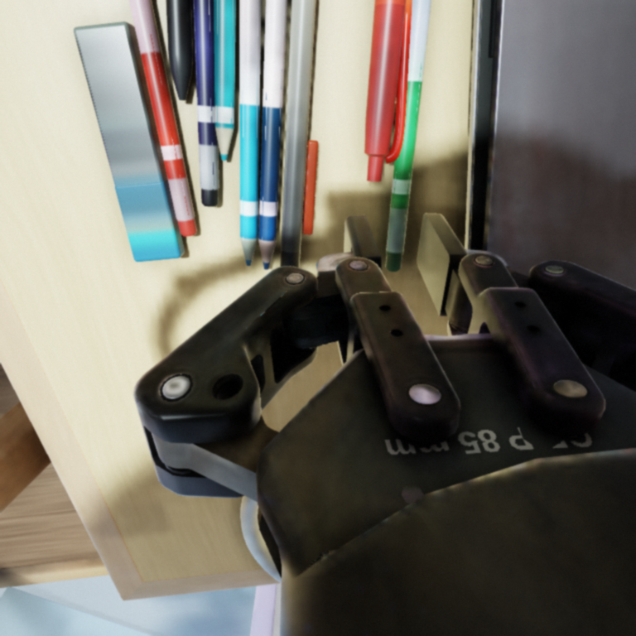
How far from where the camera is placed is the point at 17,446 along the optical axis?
26.3 cm

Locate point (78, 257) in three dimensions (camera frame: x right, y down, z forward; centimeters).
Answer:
(-10.1, -2.6, 19.0)

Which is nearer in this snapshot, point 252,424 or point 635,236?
point 252,424

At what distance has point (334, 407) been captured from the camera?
0.276ft

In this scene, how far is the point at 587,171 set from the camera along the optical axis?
0.520ft

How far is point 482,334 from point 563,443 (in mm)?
33

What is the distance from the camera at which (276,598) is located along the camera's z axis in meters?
1.053

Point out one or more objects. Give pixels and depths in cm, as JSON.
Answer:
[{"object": "teal white pencil", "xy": [224, 91], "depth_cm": 15.8}, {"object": "light blue white pencil", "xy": [253, 70], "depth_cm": 15.6}, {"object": "red pen", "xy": [396, 12], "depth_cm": 14.6}, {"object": "dark blue white pencil", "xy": [277, 48], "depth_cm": 15.3}, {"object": "red pink pencil", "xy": [150, 34], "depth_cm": 15.1}, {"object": "green pencil", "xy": [393, 233], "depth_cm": 18.0}]

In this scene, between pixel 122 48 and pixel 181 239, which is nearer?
pixel 122 48

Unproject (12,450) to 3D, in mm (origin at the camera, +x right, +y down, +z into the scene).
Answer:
(-176, 76, 259)

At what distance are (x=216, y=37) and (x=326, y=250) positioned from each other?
8.5 centimetres

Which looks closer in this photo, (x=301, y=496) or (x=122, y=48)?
(x=301, y=496)

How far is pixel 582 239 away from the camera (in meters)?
0.168

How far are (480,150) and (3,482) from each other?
0.964 ft

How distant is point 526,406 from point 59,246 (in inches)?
7.33

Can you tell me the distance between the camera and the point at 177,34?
150 millimetres

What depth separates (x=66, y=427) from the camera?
0.743 ft

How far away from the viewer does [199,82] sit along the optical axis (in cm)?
15.7
